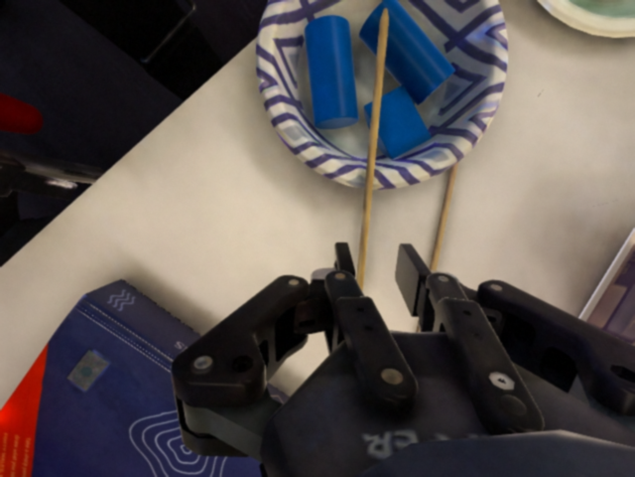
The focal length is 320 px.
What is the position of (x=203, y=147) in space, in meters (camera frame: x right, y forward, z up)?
(-0.082, 0.231, 0.065)

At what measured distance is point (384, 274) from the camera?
0.241 meters

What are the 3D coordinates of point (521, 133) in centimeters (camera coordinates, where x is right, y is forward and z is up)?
(14.7, 23.1, 7.5)

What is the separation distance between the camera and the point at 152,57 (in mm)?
321

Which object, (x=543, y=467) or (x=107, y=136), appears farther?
(x=107, y=136)

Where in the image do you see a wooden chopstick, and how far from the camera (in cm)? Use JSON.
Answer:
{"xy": [381, 37], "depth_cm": 16.4}

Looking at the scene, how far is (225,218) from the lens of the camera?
23.6 centimetres

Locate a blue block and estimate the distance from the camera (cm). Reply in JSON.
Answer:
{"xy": [403, 122], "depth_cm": 21.0}

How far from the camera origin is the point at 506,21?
0.734ft

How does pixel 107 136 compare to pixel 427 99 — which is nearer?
pixel 427 99

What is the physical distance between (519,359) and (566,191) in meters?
0.177

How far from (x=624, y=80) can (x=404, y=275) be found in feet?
0.751

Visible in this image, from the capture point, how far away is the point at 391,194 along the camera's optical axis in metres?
0.235

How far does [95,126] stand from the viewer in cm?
95.5

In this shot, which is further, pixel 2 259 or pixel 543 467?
pixel 2 259

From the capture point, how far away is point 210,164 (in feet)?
0.762

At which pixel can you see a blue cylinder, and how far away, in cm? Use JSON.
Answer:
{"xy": [332, 79], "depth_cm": 19.6}

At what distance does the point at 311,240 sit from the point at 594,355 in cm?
17.3

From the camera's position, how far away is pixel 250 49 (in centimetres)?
22.4

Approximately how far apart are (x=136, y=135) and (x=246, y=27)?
45.3cm
